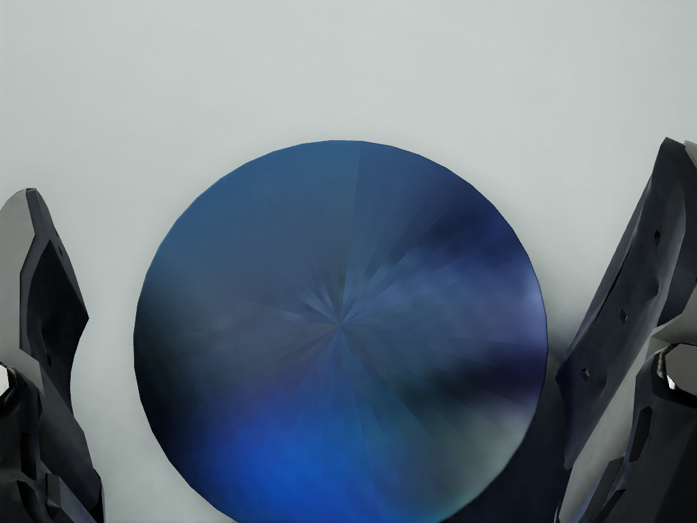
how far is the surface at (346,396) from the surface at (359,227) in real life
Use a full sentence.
The 3D distance between the surface at (359,227) and the surface at (346,396) comes to 32 mm.
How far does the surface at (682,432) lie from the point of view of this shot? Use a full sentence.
The estimated depth of the surface at (682,432) from the camera is 70 mm.
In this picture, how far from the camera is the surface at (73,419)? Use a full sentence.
The range from the camera to the surface at (73,419) is 104 mm.
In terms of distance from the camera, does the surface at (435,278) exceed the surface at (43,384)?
yes
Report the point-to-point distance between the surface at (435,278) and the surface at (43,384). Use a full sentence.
The distance of the surface at (435,278) from the surface at (43,384) is about 69 mm.
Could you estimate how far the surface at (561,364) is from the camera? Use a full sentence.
From where the picture was taken, the surface at (561,364) is about 134 mm away.
